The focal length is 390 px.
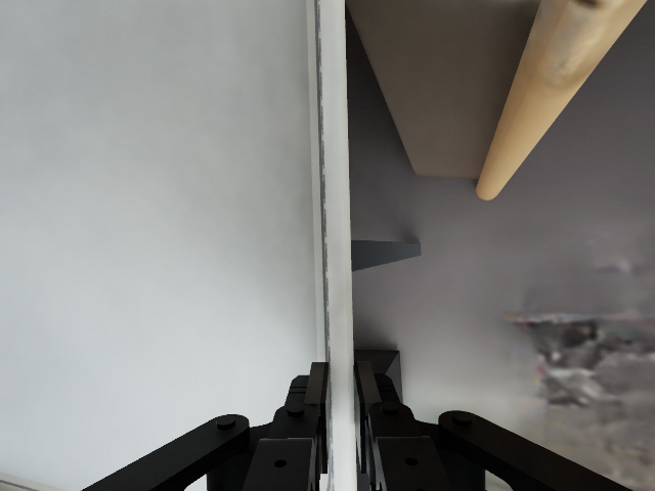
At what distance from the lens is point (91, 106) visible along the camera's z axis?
0.665 ft

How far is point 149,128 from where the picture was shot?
0.192 meters

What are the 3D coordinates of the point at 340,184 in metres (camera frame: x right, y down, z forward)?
(0.005, -0.022, 0.138)

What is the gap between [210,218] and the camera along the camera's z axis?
185mm

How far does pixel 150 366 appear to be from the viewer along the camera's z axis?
0.667 feet

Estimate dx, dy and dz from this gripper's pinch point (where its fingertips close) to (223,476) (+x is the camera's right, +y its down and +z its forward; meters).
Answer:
(-0.032, 0.002, -0.048)

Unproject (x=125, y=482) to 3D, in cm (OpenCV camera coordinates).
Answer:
(-4.2, 5.0, 8.2)

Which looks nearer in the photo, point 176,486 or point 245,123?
point 176,486

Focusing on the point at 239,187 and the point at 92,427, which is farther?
the point at 92,427

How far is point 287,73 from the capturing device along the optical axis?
0.547 ft

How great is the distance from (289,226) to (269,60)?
7.2cm

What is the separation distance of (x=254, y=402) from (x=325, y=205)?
10.5 centimetres

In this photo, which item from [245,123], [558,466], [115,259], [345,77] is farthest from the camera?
[115,259]

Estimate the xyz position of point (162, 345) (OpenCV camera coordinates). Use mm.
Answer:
(-85, 51, 200)

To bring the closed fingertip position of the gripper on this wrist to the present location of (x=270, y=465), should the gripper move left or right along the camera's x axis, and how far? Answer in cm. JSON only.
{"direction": "left", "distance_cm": 1.7}

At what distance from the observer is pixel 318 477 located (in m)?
0.108

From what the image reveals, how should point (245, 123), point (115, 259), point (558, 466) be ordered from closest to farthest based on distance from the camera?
point (558, 466) → point (245, 123) → point (115, 259)

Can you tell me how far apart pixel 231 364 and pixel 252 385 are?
0.046 ft

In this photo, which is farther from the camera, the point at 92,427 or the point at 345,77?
the point at 92,427

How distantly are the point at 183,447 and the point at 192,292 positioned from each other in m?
0.106

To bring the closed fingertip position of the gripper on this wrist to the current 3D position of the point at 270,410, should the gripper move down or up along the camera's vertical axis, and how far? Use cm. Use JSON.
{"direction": "down", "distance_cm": 2.2}

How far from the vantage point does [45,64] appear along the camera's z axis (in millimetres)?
211

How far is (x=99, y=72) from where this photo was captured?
199mm

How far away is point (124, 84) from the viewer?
195 mm

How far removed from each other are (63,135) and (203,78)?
9.2cm

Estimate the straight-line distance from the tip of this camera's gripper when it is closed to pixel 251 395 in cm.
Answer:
5.9
